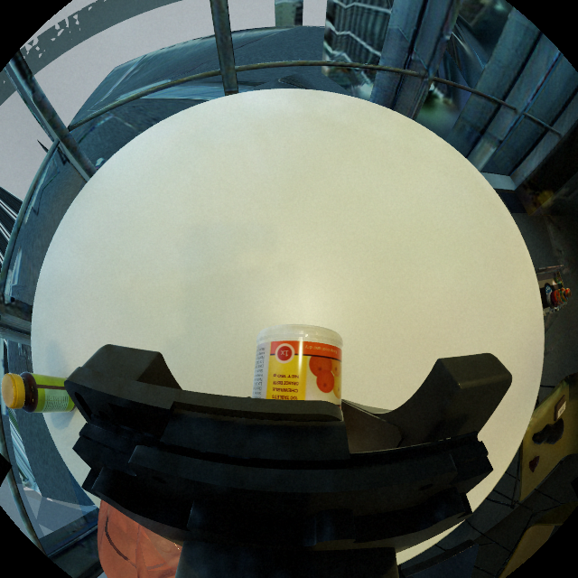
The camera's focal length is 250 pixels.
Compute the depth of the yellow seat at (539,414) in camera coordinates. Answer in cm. 49.4 cm.
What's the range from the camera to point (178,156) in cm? 36.7 cm.
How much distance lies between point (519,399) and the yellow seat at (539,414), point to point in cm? 71.7 cm.
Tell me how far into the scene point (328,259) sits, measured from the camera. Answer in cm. 29.5 cm.
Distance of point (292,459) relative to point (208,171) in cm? 40.4 cm.
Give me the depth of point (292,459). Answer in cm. 2.9 cm.
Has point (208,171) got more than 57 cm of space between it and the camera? No.
